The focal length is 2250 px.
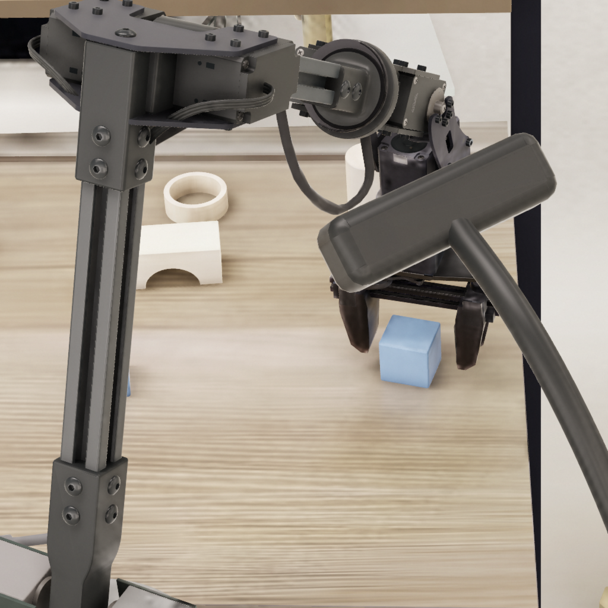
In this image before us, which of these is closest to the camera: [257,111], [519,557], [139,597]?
[257,111]

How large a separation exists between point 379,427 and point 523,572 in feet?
0.455

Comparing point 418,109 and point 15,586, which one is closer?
point 15,586

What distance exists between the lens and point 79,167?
933 mm

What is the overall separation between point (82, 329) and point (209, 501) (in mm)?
293

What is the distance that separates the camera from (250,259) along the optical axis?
1.402 m

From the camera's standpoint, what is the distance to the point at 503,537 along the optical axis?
1.197 m

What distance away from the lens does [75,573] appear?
99.1cm

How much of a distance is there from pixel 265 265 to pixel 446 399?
170mm

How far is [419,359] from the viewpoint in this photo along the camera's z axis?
1284 mm

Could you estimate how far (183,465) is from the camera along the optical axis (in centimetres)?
125.5

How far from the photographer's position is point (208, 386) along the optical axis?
4.288ft

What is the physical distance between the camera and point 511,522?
120.6 centimetres

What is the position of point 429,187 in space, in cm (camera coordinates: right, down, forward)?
(4.7, -4.3, 84.0)

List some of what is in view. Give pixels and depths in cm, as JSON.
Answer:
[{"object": "blue cube", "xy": [398, 354], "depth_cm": 128.7}, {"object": "white arch block", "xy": [196, 258], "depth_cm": 137.0}]

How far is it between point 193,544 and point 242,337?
176 mm

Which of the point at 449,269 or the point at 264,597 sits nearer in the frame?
the point at 264,597

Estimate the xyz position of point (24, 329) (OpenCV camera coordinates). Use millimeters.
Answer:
(-169, 15, 1358)
